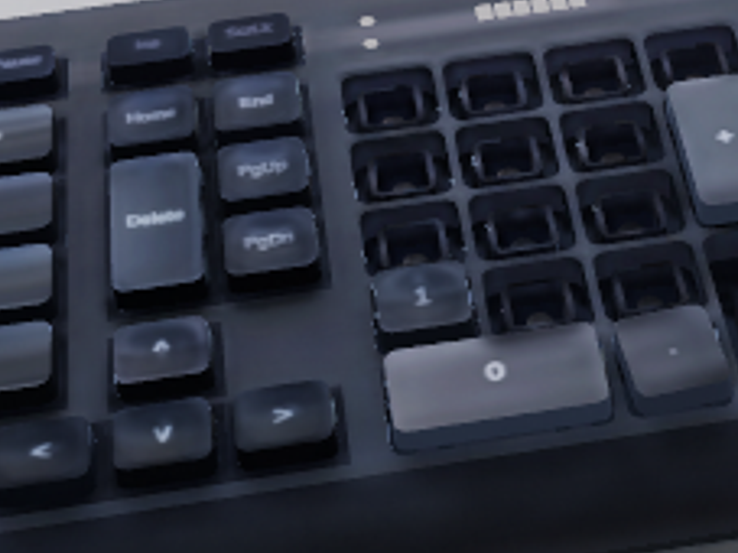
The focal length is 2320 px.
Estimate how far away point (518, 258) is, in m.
0.396
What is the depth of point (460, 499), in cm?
35.9
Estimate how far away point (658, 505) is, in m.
0.359
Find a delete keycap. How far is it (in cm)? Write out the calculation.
Pixel: (160, 235)
Endpoints: (110, 234), (204, 228)
Size in pixels = √((204 - 110)² + (234 - 228)²) = 94 px
True size ≈ 1.6 cm
Depth = focal length · true size / size in pixels = 2320 · 1.6 / 94 = 39.5 cm
